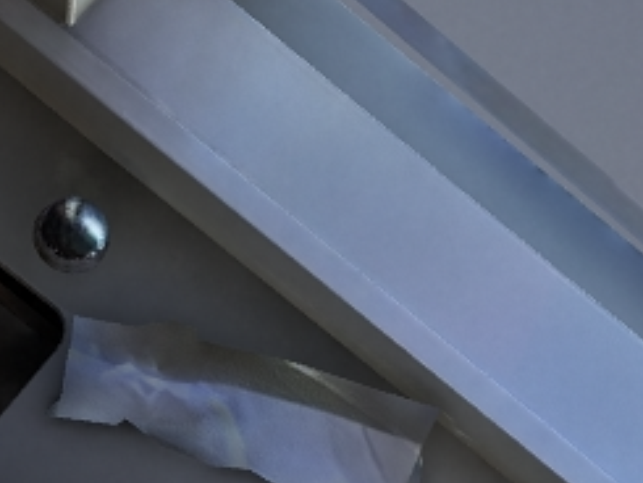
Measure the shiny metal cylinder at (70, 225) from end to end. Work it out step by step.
True size ≈ 4.3 cm
Opposite edges: (70, 196), (70, 267)
Apparent size = 267 − 196 = 71 px
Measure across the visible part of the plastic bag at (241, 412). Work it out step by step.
True size ≈ 22.4 cm
Opposite edges: (68, 355), (411, 469)
Apparent size = √((411 − 68)² + (469 − 355)²) = 361 px
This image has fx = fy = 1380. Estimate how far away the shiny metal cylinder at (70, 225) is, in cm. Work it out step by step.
Depth = focal length × true size / apparent size = 1380 × 4.3 / 71 = 83.6 cm
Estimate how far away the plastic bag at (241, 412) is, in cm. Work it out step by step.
Depth = focal length × true size / apparent size = 1380 × 22.4 / 361 = 85.6 cm
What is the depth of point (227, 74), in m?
0.844
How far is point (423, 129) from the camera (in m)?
0.995
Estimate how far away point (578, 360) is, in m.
0.864
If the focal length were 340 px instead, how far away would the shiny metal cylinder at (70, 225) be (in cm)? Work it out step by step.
Depth = focal length × true size / apparent size = 340 × 4.3 / 71 = 20.6 cm
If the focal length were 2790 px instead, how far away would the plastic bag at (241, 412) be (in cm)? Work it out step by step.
Depth = focal length × true size / apparent size = 2790 × 22.4 / 361 = 173.1 cm
